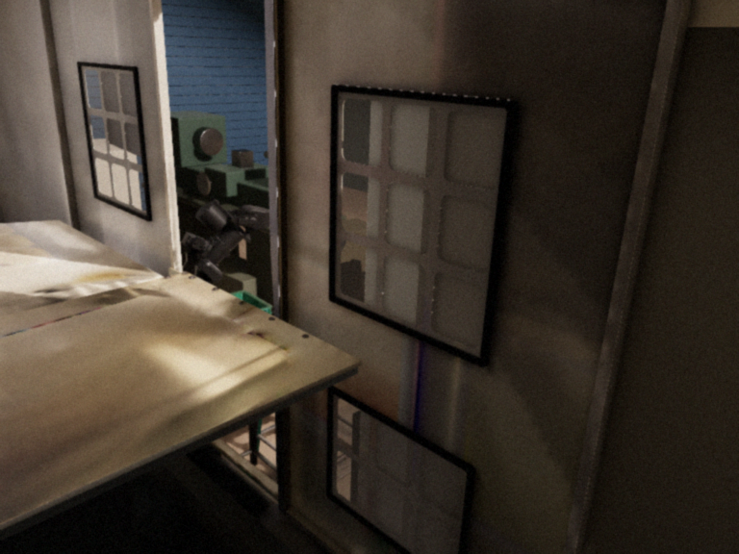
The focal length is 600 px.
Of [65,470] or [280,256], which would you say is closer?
[65,470]

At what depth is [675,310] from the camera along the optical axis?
60.2 cm

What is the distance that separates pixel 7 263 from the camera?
1347 millimetres

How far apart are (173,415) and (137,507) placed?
89.1cm

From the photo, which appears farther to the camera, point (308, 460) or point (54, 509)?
point (308, 460)

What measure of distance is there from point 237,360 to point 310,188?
28.9 centimetres

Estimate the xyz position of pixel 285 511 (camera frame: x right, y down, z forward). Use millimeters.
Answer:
(-168, 466, 1201)

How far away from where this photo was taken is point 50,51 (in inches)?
60.10

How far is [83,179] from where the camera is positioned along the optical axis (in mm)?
1602

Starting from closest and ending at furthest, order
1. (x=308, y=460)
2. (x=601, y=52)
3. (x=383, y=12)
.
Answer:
(x=601, y=52) < (x=383, y=12) < (x=308, y=460)

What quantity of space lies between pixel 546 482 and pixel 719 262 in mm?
349

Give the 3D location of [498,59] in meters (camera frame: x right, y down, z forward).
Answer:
(0.144, -0.242, 0.671)

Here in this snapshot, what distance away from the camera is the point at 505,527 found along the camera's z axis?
0.822 metres

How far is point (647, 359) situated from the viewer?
0.634 meters

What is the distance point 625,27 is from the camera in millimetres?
570

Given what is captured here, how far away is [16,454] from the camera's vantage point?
2.171 ft

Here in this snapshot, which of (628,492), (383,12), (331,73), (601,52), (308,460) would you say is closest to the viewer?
(601,52)

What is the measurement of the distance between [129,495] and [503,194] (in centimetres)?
59.4

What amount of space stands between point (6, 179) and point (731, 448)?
227.7cm

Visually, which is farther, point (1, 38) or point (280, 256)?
point (1, 38)

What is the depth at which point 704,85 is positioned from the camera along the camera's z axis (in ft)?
1.770

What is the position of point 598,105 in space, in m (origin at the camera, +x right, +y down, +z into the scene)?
(0.230, -0.172, 0.605)

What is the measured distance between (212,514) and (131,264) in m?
0.594
